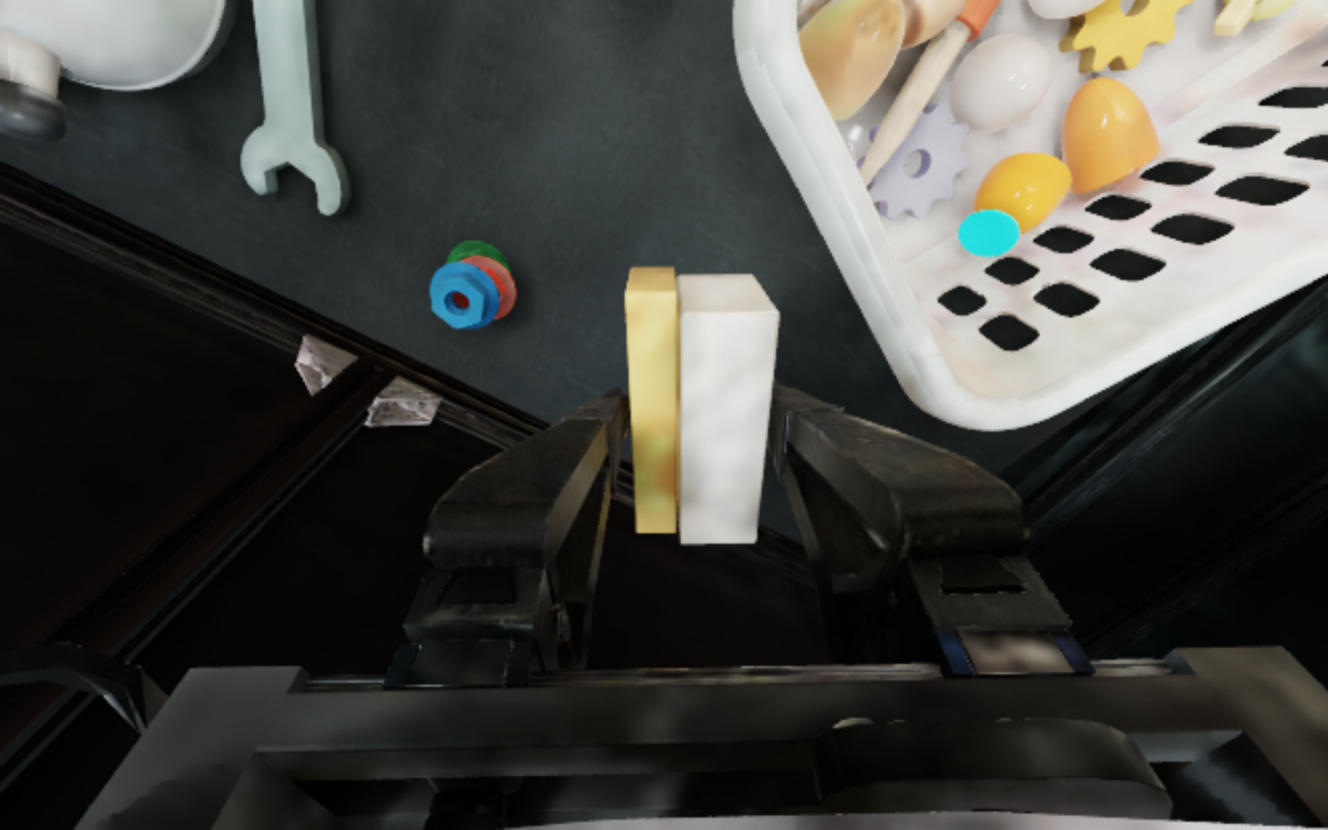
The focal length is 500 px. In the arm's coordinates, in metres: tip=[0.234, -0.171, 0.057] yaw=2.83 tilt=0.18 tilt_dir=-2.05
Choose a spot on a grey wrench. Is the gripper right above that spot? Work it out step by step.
Grey wrench: at (274, 142)
Spot straight below the gripper: (691, 383)
Error right in the picture ≈ -0.186 m
Error up in the picture ≈ 0.068 m
Picture right, in the arm's axes = (cos(yaw), sin(yaw)) = (cos(2.83), sin(2.83)) = (-0.952, 0.307)
Picture up, in the arm's axes = (-sin(yaw), cos(yaw)) = (-0.307, -0.952)
Move = error right * picture right + error up * picture up = -0.186 * (-0.952, 0.307) + 0.068 * (-0.307, -0.952) = (0.156, -0.122) m
New position = tip + move = (0.234, -0.171) + (0.156, -0.122) = (0.390, -0.293) m
Distance to move = sqrt(0.156^2 + (-0.122)^2) = 0.198 m
Lined up (within 0.02 m)? 0.198 >= 0.02, so no
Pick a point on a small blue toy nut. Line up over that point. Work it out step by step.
Small blue toy nut: at (478, 310)
Spot straight below the gripper: (691, 383)
Error right in the picture ≈ -0.097 m
Error up in the picture ≈ -0.004 m
Picture right, in the arm's axes = (cos(yaw), sin(yaw)) = (cos(2.83), sin(2.83)) = (-0.952, 0.307)
Picture up, in the arm's axes = (-sin(yaw), cos(yaw)) = (-0.307, -0.952)
Move = error right * picture right + error up * picture up = -0.097 * (-0.952, 0.307) + (-0.004) * (-0.307, -0.952) = (0.094, -0.026) m
New position = tip + move = (0.234, -0.171) + (0.094, -0.026) = (0.328, -0.197) m
Distance to move = sqrt(0.094^2 + (-0.026)^2) = 0.098 m
Already lined up (within 0.02 m)? 0.098 >= 0.02, so no
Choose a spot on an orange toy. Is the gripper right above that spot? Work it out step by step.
Orange toy: at (1104, 121)
Spot straight below the gripper: (691, 383)
Error right in the picture ≈ 0.188 m
Error up in the picture ≈ 0.074 m
Picture right, in the arm's axes = (cos(yaw), sin(yaw)) = (cos(2.83), sin(2.83)) = (-0.952, 0.307)
Picture up, in the arm's axes = (-sin(yaw), cos(yaw)) = (-0.307, -0.952)
Move = error right * picture right + error up * picture up = 0.188 * (-0.952, 0.307) + 0.074 * (-0.307, -0.952) = (-0.202, -0.013) m
New position = tip + move = (0.234, -0.171) + (-0.202, -0.013) = (0.032, -0.184) m
Distance to move = sqrt((-0.202)^2 + (-0.013)^2) = 0.202 m
Lined up (within 0.02 m)? 0.202 >= 0.02, so no
